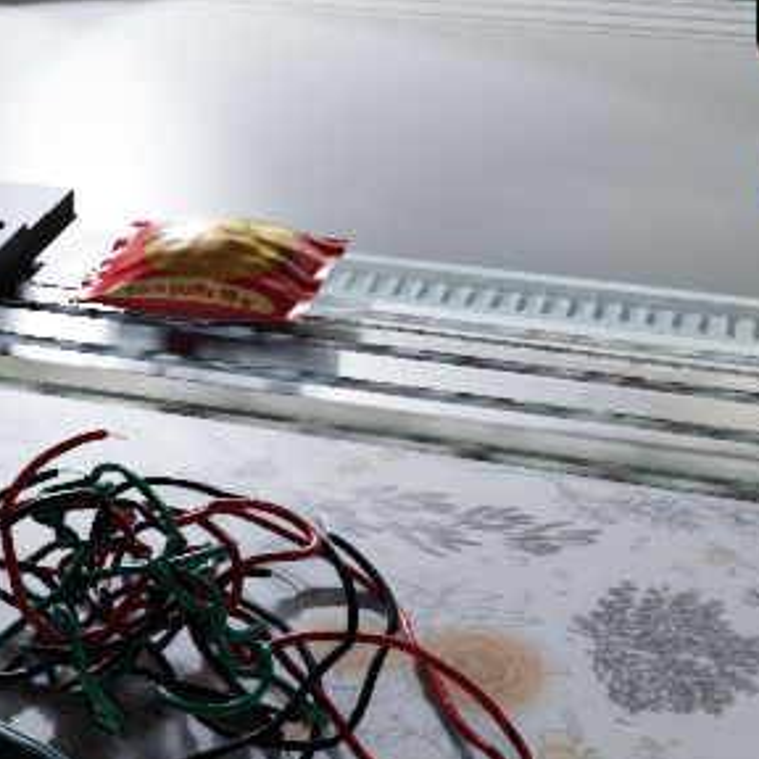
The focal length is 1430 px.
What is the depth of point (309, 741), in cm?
40.1
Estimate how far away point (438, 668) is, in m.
0.41
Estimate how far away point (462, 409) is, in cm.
55.7
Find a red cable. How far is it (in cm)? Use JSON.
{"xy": [409, 646], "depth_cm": 40.7}
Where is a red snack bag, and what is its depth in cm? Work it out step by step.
Pixel: (227, 272)
Edges: (97, 267), (332, 267)
Size in the image = 332 - 97 = 235 px
Physical size ≈ 10.4 cm
Depth = focal length · physical size / size in the image = 1430 · 10.4 / 235 = 63.3 cm
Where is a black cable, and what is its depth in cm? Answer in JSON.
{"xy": [238, 736], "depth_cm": 40.3}
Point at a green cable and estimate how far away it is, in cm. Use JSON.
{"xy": [119, 726], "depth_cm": 38.3}
